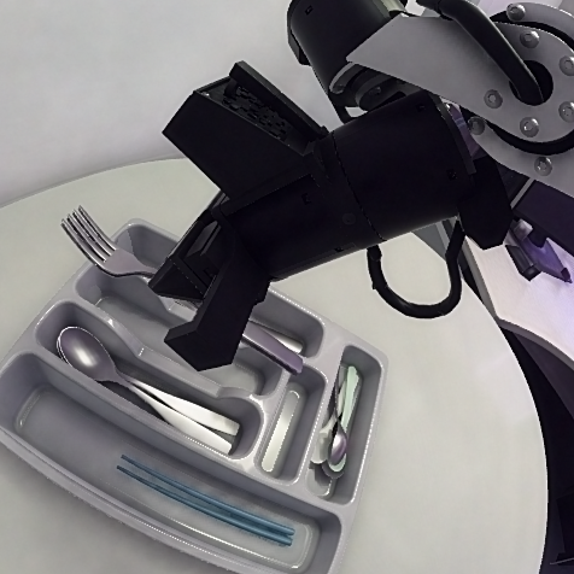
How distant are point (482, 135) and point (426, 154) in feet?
0.083

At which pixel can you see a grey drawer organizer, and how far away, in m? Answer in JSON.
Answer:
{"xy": [128, 321], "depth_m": 0.356}

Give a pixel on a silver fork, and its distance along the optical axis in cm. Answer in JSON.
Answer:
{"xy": [128, 264], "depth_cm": 22.1}

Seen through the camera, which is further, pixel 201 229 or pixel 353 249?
pixel 201 229

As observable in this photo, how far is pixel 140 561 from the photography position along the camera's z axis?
8.53 inches

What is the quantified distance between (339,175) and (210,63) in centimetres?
51.0

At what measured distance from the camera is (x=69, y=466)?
0.791ft

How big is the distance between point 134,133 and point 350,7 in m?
0.495

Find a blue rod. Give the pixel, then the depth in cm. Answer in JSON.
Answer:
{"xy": [250, 528], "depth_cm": 26.2}

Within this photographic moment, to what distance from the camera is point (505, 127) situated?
0.081 m

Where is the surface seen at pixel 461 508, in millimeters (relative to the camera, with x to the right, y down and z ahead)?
(239, 284, 354)

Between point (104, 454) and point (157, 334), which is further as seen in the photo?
point (157, 334)

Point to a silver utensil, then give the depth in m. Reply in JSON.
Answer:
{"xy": [222, 421], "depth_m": 0.324}

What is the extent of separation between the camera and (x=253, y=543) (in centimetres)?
26.0

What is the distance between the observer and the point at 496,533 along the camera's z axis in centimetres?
34.3

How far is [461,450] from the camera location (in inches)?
16.16

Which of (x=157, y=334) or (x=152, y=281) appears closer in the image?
(x=152, y=281)

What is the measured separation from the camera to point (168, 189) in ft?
1.701

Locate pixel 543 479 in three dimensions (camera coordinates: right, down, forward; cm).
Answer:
(46.6, 32.2, 43.0)

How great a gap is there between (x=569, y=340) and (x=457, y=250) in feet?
3.193

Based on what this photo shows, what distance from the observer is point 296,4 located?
0.414ft
